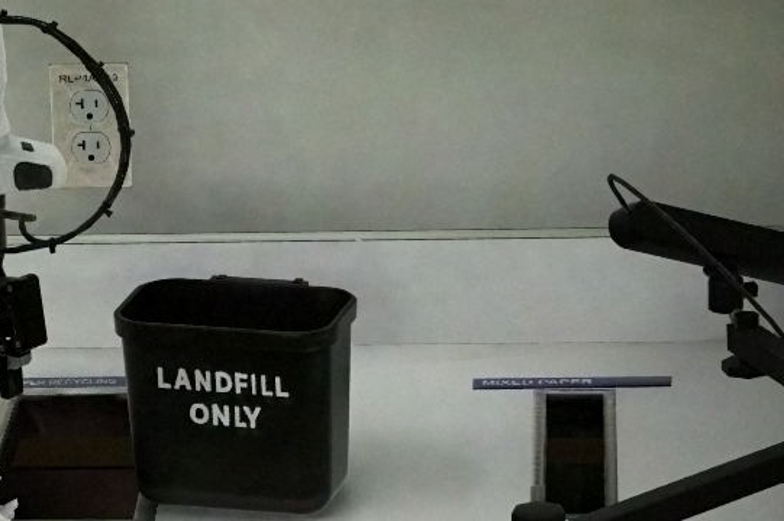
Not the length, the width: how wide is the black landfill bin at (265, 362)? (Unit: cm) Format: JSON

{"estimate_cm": 18}

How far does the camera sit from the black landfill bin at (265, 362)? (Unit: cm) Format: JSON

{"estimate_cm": 427}

